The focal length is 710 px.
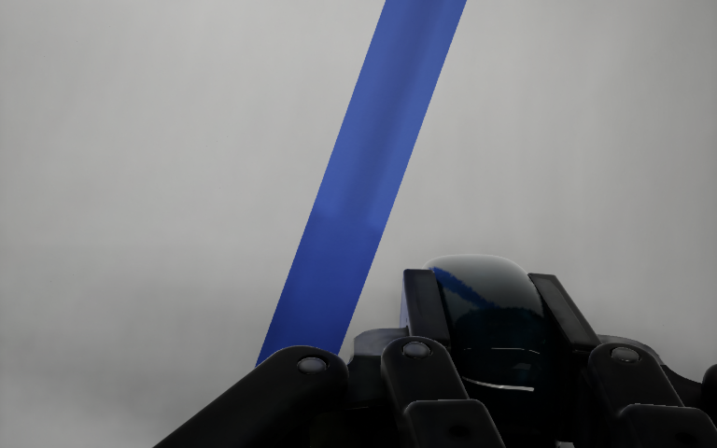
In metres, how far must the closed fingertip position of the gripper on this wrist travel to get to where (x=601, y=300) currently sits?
0.076

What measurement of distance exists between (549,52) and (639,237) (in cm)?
6.6

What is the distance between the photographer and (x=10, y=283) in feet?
0.739

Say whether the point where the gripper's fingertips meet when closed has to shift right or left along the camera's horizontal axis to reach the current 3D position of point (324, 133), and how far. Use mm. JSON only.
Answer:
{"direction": "left", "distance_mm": 39}

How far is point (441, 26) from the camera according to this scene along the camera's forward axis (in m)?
0.222

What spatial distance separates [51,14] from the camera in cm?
21.8

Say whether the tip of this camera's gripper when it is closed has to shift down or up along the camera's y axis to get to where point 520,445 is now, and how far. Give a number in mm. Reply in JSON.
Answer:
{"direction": "down", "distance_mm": 23}

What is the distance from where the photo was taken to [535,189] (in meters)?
0.227

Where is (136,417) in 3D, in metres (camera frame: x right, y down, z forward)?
(-0.072, 0.062, 0.230)

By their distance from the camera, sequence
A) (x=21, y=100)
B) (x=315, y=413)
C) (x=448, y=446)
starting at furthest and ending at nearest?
(x=21, y=100)
(x=315, y=413)
(x=448, y=446)

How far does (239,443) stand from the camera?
100mm

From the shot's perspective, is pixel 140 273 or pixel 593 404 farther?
pixel 140 273

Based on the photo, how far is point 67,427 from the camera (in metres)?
0.230

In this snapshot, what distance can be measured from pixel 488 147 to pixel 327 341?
0.263 ft

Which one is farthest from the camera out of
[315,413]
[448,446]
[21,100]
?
[21,100]

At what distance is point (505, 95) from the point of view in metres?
0.224

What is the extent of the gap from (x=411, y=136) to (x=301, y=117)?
3.5cm

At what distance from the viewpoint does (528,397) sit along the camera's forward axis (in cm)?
13.9

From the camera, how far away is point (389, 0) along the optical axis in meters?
0.221

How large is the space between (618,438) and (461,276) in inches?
2.45

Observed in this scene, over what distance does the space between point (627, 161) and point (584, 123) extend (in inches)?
0.73

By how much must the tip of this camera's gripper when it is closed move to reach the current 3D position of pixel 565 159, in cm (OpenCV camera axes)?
(3.7, -4.2, 5.3)

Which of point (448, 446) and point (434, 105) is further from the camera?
point (434, 105)

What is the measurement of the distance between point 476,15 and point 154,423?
6.51 inches

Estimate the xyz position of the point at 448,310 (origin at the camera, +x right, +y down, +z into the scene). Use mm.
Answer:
(19, 19, 153)

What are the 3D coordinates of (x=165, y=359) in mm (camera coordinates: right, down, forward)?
(-62, 44, 229)
